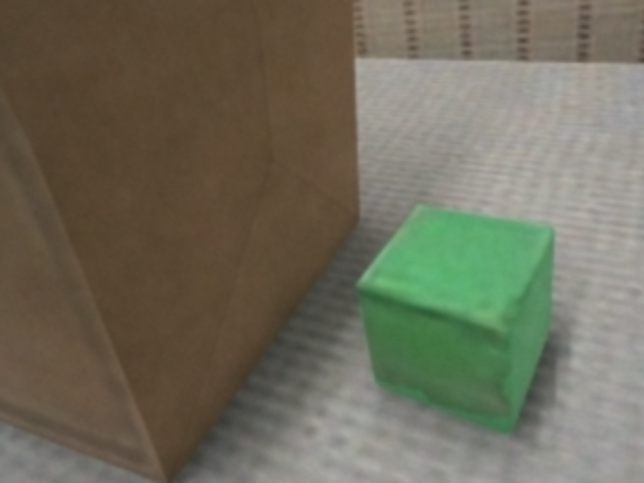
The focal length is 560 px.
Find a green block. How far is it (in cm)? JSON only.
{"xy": [477, 364], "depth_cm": 17.6}
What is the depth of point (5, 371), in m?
0.191
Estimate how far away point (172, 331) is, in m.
0.172
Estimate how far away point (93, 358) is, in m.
0.160
